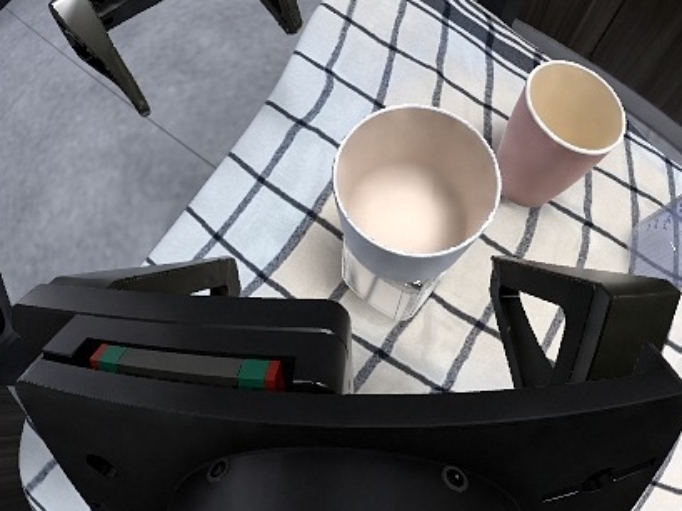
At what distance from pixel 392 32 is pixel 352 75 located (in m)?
0.059

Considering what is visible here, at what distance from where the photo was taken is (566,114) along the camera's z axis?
0.904 feet

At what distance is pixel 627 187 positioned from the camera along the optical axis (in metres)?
0.322

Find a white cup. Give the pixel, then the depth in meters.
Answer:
(381, 176), 0.226 meters

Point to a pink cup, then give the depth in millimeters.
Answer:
(529, 182), 278 millimeters

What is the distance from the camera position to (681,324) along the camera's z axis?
28.7 centimetres

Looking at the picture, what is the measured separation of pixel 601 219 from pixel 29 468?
1.726ft

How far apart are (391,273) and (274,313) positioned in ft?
0.419

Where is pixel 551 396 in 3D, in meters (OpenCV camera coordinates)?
(0.025, 0.018, 0.046)

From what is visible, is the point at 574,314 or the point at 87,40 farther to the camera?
the point at 87,40

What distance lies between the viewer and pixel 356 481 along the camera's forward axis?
42mm

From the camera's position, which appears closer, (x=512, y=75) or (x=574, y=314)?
(x=574, y=314)

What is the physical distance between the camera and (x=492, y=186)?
0.167 m

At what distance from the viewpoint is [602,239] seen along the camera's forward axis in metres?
0.311

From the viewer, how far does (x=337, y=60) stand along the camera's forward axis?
35.7cm

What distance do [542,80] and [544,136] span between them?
56 millimetres

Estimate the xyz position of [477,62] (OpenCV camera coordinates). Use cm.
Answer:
(12.6, -17.9, 35.3)

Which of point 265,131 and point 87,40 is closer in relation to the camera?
point 87,40

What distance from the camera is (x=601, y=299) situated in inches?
2.75
